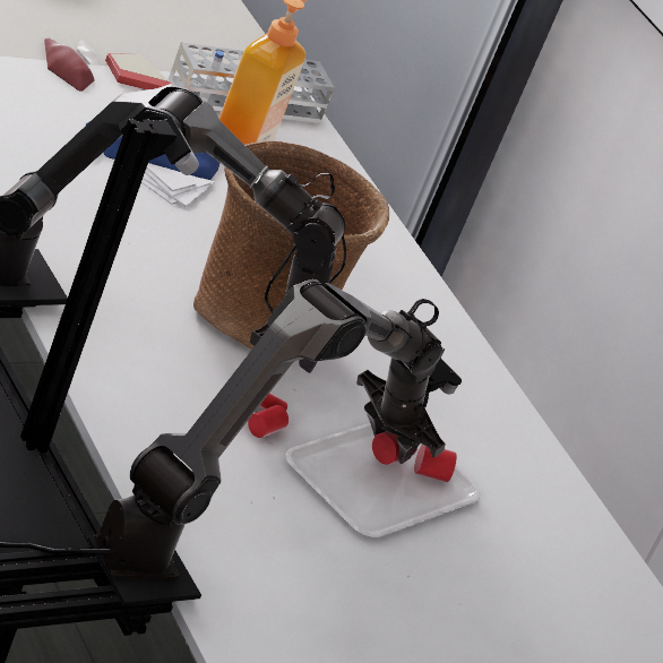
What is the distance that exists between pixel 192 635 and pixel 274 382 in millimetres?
335

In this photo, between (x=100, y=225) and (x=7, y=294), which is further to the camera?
(x=7, y=294)

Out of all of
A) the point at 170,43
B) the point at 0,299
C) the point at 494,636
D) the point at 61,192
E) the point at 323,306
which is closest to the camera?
the point at 323,306

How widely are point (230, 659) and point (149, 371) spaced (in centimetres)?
57.5

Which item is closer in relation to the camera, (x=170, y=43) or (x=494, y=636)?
(x=494, y=636)

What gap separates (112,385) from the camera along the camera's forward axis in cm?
327.4

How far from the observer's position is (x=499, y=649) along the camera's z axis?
3.091m

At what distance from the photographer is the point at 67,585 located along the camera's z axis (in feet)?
13.276

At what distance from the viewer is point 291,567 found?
3.083 meters

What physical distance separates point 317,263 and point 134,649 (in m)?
1.090

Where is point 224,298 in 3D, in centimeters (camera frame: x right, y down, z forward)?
(-15.9, -5.0, 342.5)

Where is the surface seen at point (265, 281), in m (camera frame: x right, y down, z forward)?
(-0.097, -0.074, 3.377)

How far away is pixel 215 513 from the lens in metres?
3.121

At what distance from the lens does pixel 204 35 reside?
13.887ft

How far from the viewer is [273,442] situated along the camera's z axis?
329.3 centimetres

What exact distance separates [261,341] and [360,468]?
0.489 meters

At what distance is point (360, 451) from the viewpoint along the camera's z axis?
3.340 m
